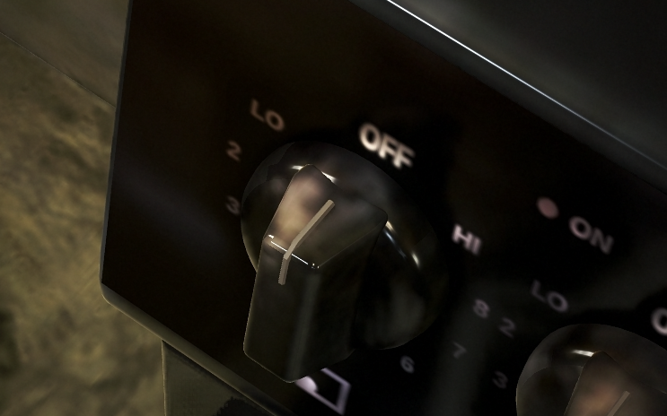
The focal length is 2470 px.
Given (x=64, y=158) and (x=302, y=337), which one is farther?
(x=64, y=158)

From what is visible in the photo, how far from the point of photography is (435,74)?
0.493 meters

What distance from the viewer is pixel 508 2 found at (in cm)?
49.0

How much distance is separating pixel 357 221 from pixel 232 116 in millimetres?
45

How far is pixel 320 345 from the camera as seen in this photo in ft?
1.748

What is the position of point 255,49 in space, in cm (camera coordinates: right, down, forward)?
(-1.6, -3.3, 52.2)

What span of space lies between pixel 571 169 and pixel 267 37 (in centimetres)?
7.4

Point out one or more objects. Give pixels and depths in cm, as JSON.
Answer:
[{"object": "range knob", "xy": [368, 244], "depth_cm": 51.5}]

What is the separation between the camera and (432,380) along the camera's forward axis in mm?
553

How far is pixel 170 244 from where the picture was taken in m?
0.583

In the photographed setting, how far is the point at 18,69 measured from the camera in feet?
2.917

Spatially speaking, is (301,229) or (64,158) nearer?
(301,229)

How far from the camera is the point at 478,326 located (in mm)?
532

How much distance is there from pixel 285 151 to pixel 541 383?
74 millimetres

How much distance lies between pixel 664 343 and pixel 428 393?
0.075 m

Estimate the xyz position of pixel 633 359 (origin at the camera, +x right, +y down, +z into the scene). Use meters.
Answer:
(0.060, 0.031, 0.498)

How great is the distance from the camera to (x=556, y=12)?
489 millimetres

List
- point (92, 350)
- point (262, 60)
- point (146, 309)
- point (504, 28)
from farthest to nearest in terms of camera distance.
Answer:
point (92, 350) > point (146, 309) > point (262, 60) > point (504, 28)
